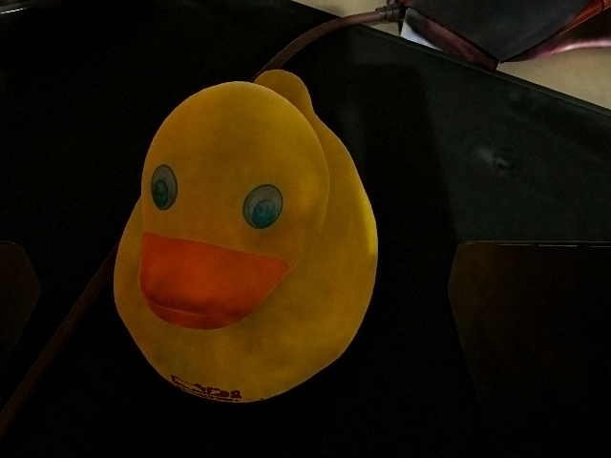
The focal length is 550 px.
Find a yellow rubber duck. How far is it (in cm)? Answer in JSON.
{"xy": [246, 337], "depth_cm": 10.9}
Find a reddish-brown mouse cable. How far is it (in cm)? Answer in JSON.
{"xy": [90, 292], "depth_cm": 13.9}
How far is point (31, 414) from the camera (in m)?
0.128
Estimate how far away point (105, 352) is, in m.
0.135
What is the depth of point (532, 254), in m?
0.064
